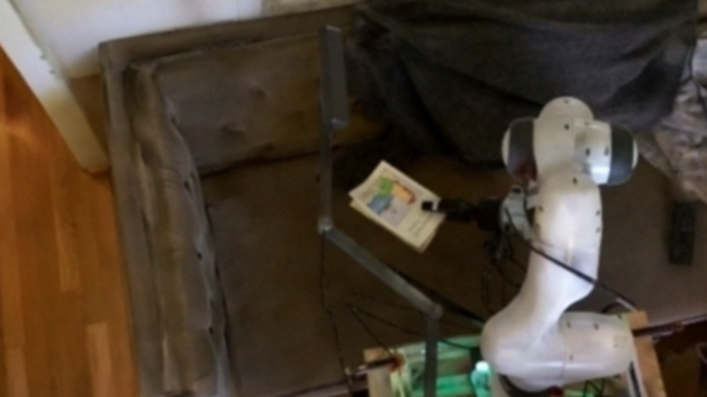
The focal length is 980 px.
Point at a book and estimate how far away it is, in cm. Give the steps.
Location: (386, 206)
Opposite edges: (366, 181), (437, 230)
Apparent size = √((437 − 366)² + (230 − 181)²) = 86 px
True size ≈ 19.7 cm
Distance = focal length × true size / apparent size = 980 × 19.7 / 86 = 224.5 cm
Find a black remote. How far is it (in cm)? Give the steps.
Location: (680, 228)
Opposite edges: (680, 265), (685, 201)
Apparent size = √((685 − 680)² + (265 − 201)²) = 64 px
True size ≈ 15.9 cm
Distance = focal length × true size / apparent size = 980 × 15.9 / 64 = 243.5 cm
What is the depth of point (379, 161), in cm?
238.9
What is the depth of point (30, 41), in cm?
209.5
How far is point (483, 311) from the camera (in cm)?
234.0
